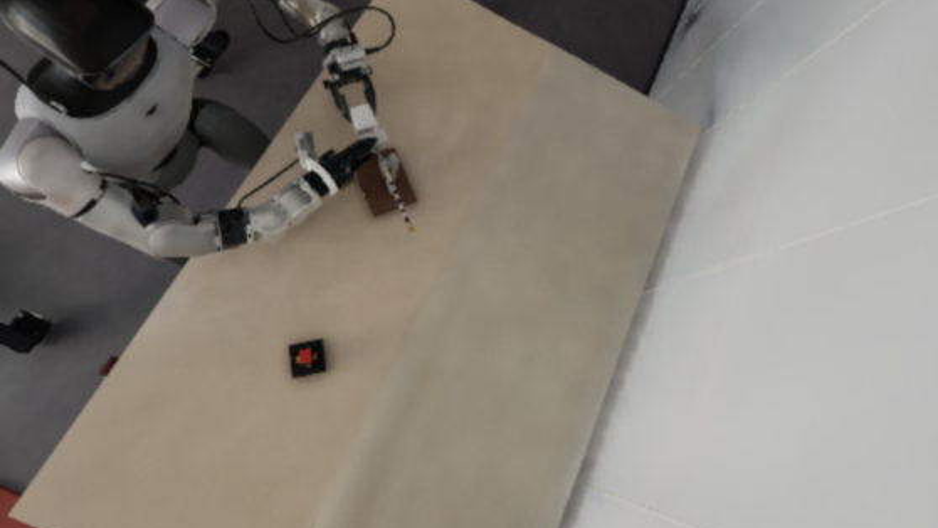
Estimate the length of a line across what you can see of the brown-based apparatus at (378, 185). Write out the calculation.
Real size ≈ 9.0 cm
Edge pixels: (363, 193), (406, 174)
Size in the image = sqrt((406 - 363)^2 + (193 - 174)^2) = 47 px
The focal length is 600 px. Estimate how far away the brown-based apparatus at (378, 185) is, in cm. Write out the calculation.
Distance from the camera = focal length * real size / size in the image = 600 * 9.0 / 47 = 114.9 cm
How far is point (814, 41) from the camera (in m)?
1.204
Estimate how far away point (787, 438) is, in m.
0.717
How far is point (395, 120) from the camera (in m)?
1.241
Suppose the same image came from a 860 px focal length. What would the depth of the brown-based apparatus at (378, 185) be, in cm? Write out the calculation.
Distance from the camera = focal length * real size / size in the image = 860 * 9.0 / 47 = 164.7 cm
